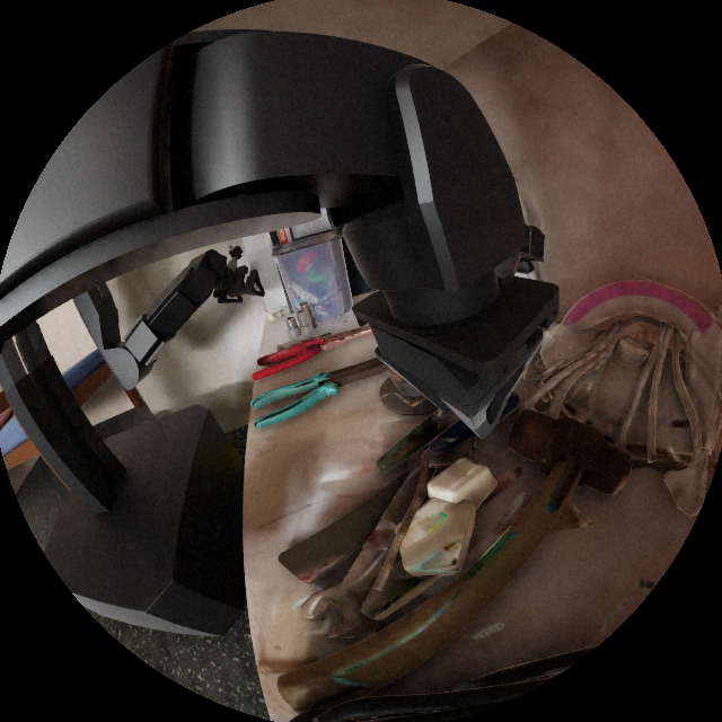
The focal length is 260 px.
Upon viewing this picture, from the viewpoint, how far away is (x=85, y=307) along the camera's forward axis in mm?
320

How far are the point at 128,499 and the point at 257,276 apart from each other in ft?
2.066

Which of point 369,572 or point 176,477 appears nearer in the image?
point 369,572

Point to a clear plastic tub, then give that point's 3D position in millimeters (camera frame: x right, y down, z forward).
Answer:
[323, 266], at (-78, -195, 500)

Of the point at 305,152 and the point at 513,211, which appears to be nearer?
the point at 305,152

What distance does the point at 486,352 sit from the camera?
0.077m

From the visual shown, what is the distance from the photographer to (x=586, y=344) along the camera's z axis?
0.180m

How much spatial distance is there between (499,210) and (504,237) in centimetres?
1.1

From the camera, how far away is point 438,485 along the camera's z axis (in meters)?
0.128

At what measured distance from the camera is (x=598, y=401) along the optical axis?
0.476 ft

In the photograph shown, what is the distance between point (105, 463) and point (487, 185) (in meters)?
0.787

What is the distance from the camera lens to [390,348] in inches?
5.30

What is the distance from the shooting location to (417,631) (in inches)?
2.62

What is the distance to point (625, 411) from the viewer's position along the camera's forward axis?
0.122 m

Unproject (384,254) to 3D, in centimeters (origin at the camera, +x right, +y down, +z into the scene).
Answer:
(0.8, -3.8, 8.5)

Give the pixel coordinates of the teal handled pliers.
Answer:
[362,369]

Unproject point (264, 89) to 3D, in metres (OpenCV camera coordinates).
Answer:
(-0.025, -0.069, 0.035)

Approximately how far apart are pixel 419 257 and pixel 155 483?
25.14 inches

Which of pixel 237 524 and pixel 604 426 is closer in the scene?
pixel 604 426

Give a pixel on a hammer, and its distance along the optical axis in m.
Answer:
(599, 463), 0.105 m

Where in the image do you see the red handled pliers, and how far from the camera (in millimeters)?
[306, 348], 415 millimeters
